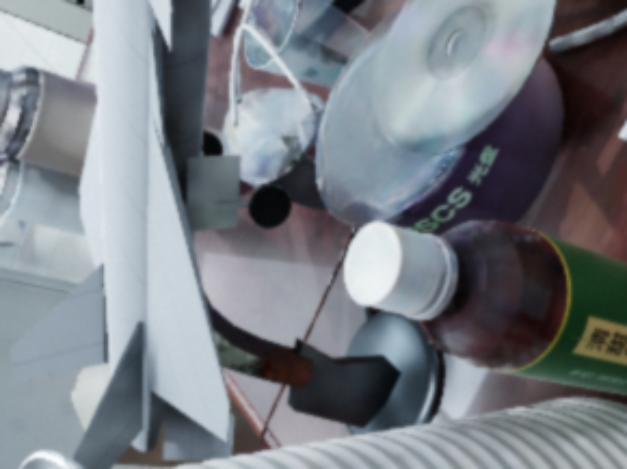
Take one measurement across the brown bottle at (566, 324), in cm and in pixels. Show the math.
True size ~ 5.3 cm
Edges: (553, 382), (584, 248)
Size in the image = sqrt((584 - 553)**2 + (382 - 248)**2) = 138 px
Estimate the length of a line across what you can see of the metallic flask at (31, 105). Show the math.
True size ~ 7.1 cm
Edges: (17, 157), (42, 69)
Size in the image = sqrt((42 - 17)**2 + (157 - 69)**2) = 91 px
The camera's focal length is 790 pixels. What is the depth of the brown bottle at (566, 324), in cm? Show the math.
Depth = focal length * true size / size in the image = 790 * 5.3 / 138 = 30.3 cm
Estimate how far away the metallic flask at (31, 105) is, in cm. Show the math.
Depth = focal length * true size / size in the image = 790 * 7.1 / 91 = 61.6 cm
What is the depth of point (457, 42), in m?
0.40
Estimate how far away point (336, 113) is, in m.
0.48
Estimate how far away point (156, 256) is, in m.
0.35
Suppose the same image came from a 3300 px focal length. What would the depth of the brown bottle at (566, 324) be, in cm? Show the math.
Depth = focal length * true size / size in the image = 3300 * 5.3 / 138 = 126.7 cm
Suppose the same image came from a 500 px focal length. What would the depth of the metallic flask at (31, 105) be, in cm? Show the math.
Depth = focal length * true size / size in the image = 500 * 7.1 / 91 = 39.0 cm
